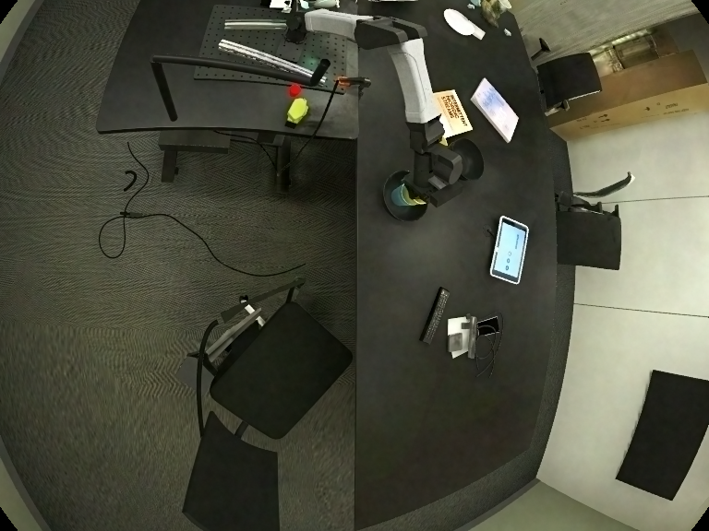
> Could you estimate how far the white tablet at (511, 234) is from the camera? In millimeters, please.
1141 millimeters
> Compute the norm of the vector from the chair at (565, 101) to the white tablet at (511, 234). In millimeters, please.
1482 millimeters
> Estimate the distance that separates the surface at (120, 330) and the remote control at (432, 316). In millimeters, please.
1536 millimeters
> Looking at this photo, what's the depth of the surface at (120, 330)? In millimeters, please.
1196 millimeters
